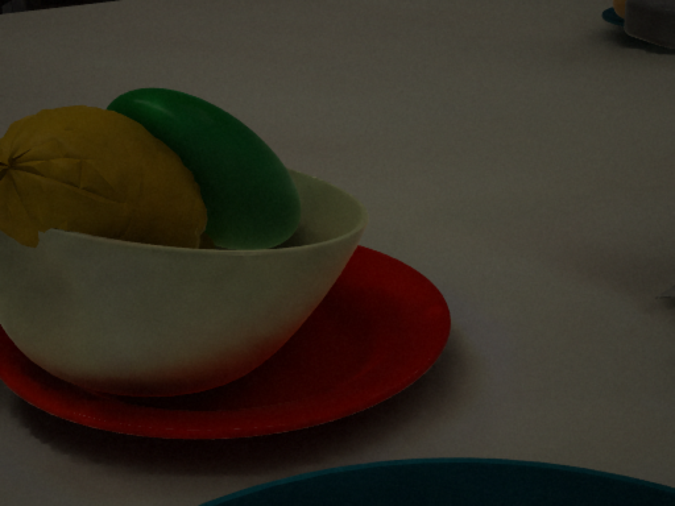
Find the depth of pixel (414, 154).
0.396 metres
Find the depth of the small white bowl at (251, 302).
0.198 metres
Find the depth of pixel (12, 435).
0.221 metres
Find the depth of pixel (538, 347).
0.253 metres
Find the depth of pixel (98, 235).
0.189 metres
